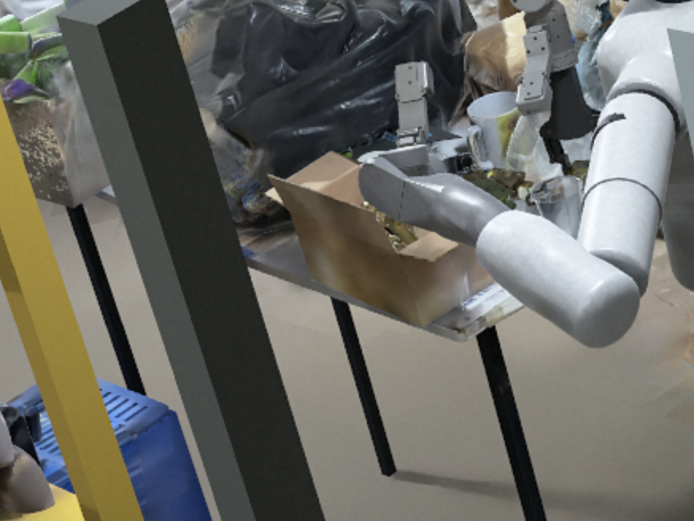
How far back from the lens is point x=499, y=134? I need it in m. Answer in JSON.
Answer: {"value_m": 3.80}
For my depth test, please say which of point x=601, y=57 and point x=323, y=16 is the farther object. Answer in JSON.
Answer: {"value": "point x=323, y=16"}
Which one is closer up, point x=372, y=135 or point x=356, y=345? Answer in JSON.
Answer: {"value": "point x=372, y=135"}
How far away does point x=504, y=372 sit from the point where this was shot? I need it in m. Answer in JSON.
Answer: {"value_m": 3.57}
How far is point x=601, y=57 from point x=499, y=134? I need it in m. Answer in JSON.
Answer: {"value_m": 0.60}
What's the range from the camera to point x=150, y=491? I need it in m. Answer in JSON.
Answer: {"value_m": 4.28}
